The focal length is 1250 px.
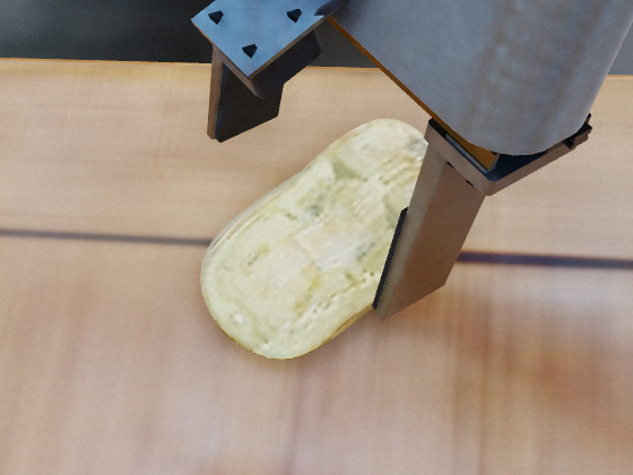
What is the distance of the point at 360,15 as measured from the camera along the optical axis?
349 millimetres

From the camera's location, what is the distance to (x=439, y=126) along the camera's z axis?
35.2 cm

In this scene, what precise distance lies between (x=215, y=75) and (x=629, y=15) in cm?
17.5

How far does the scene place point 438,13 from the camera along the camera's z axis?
32.2cm

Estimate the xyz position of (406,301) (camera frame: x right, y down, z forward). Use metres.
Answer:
(0.030, 0.022, 0.425)

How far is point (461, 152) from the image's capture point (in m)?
0.346

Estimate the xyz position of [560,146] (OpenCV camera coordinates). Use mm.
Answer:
(68, -26, 354)

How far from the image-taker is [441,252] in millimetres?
412

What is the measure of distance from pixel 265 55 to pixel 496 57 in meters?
0.067

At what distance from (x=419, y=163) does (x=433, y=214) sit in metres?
0.087

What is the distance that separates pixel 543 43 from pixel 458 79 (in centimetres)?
3.0

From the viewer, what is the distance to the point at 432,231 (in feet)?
1.285

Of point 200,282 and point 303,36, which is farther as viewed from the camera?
point 200,282

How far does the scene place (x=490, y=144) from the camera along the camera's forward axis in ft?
1.094

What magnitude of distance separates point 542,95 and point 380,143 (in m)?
0.157

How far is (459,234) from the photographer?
1.345 ft

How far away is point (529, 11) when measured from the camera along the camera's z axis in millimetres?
298

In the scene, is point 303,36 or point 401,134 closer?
point 303,36

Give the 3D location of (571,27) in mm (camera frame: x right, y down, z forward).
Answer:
(61, -50, 300)
